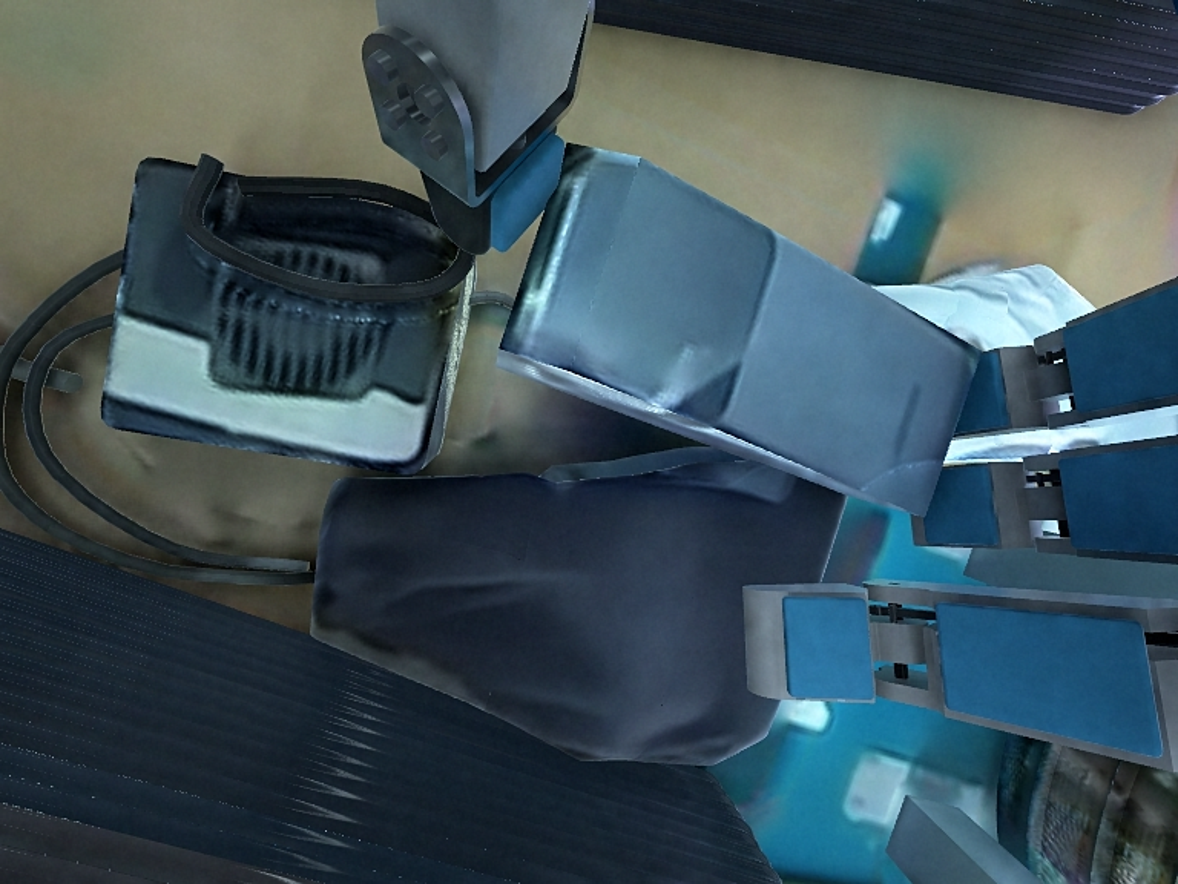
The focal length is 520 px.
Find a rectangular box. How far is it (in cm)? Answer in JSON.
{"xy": [864, 366], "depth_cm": 13.7}
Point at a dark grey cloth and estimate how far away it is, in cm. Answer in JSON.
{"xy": [614, 628], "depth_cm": 15.9}
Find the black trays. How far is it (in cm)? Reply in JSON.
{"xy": [937, 62], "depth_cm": 20.3}
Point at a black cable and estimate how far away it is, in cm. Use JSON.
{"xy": [279, 579], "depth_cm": 17.4}
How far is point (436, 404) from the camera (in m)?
0.148
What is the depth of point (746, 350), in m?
0.125
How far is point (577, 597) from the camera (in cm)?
15.9
